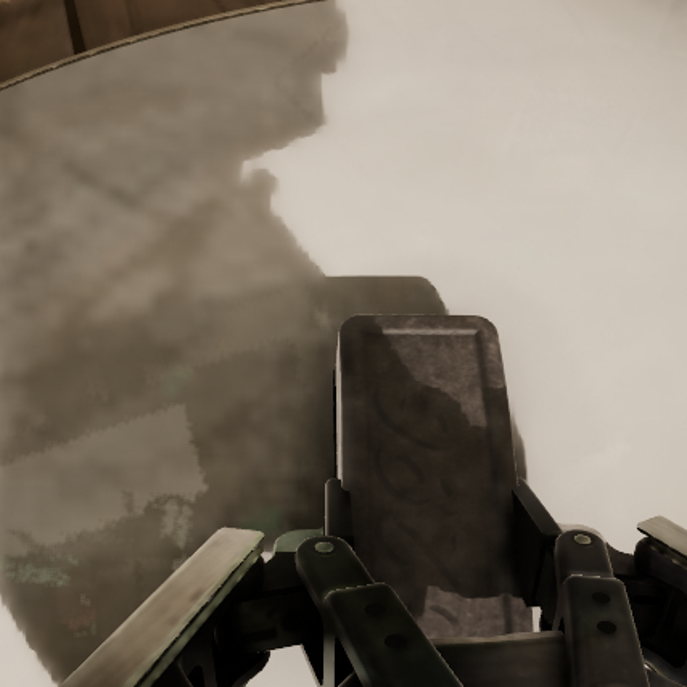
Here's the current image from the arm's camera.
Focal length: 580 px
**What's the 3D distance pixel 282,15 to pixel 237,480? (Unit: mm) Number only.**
322

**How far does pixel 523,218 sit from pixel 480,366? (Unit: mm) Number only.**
107

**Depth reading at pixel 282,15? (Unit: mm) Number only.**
356

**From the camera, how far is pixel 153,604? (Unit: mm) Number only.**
88

